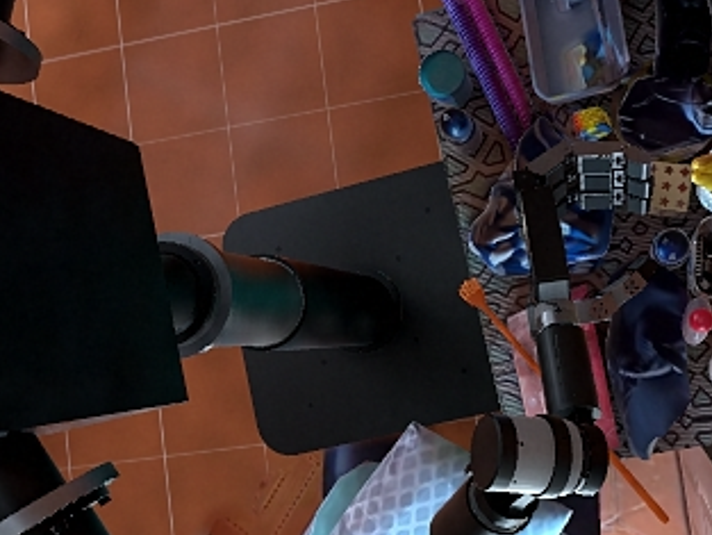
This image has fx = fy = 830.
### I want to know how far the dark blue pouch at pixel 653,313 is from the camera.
About 928 mm.

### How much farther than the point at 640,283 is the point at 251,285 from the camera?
Estimated 299 mm.

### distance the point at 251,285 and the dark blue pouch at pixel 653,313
About 548 mm.

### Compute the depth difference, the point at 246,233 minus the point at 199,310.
The gap is 903 mm.

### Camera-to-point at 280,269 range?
The depth is 1329 mm.

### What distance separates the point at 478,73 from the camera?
About 1063 mm from the camera.

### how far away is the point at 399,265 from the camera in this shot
It's roughly 1859 mm from the lens.

